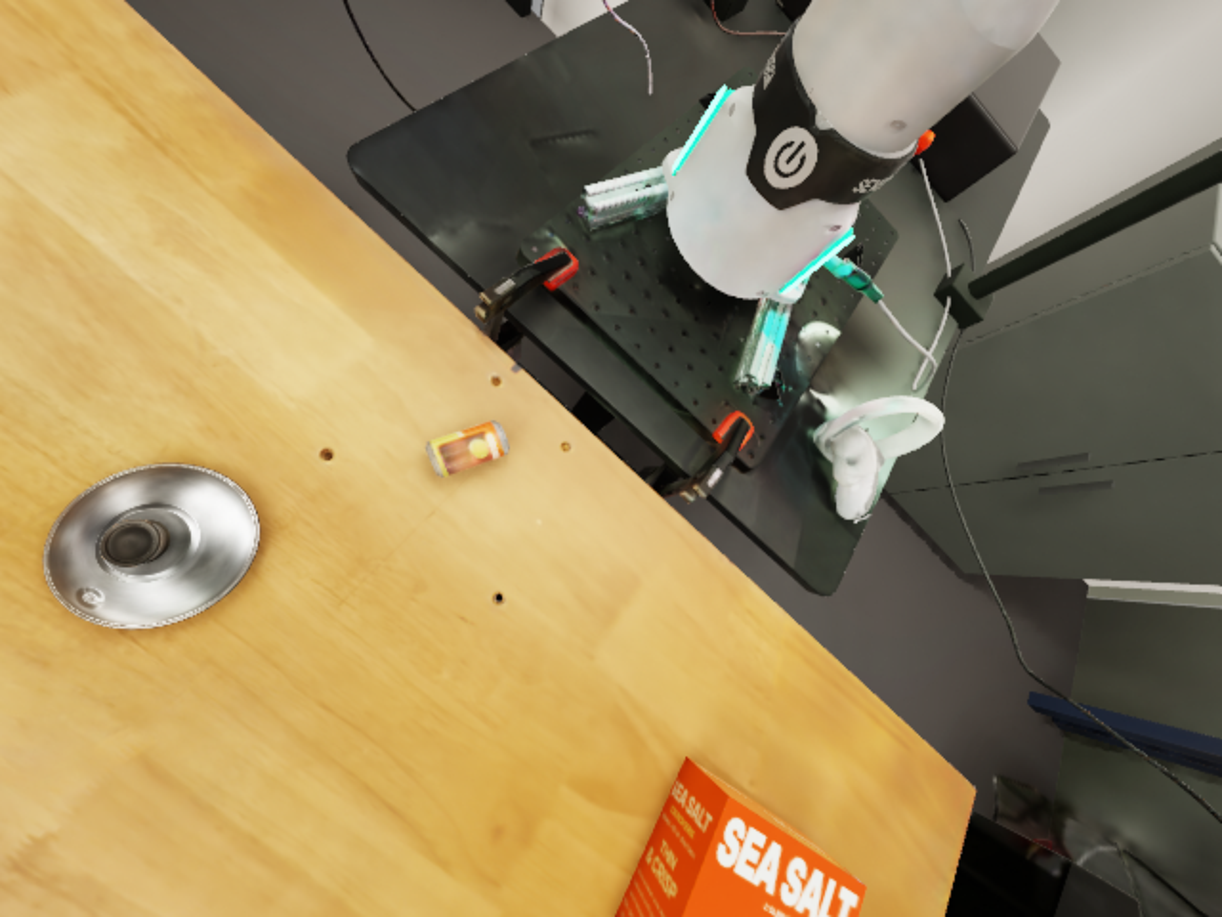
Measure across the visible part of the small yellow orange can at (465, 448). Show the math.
Real size: about 5.3 cm
Opposite edges: (431, 460), (505, 436)
Apparent size = sqrt((505 - 431)^2 + (460 - 436)^2) = 78 px
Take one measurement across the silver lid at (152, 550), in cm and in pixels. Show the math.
Real size: about 9.5 cm
Opposite edges: (132, 468), (171, 624)
Apparent size = sqrt((171 - 132)^2 + (624 - 468)^2) = 161 px
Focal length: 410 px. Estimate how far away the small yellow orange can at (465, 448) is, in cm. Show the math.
Depth = focal length * real size / apparent size = 410 * 5.3 / 78 = 27.9 cm
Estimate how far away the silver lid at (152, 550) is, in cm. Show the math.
Depth = focal length * real size / apparent size = 410 * 9.5 / 161 = 24.2 cm
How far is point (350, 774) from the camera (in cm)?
25.6
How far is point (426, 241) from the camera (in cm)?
35.3
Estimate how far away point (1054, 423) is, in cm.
100.5
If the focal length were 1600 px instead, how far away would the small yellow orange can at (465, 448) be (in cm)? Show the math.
Depth = focal length * real size / apparent size = 1600 * 5.3 / 78 = 108.7 cm
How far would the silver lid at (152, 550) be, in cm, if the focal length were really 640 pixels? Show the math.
Depth = focal length * real size / apparent size = 640 * 9.5 / 161 = 37.8 cm
